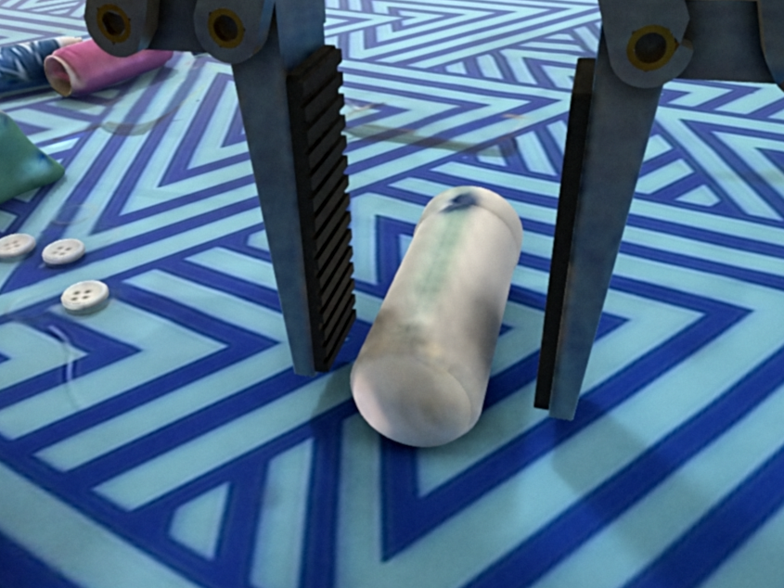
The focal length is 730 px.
width across the off-white thread spool located at (424, 396) (cm): 2.5
camera depth of the off-white thread spool located at (424, 396) (cm): 13.5
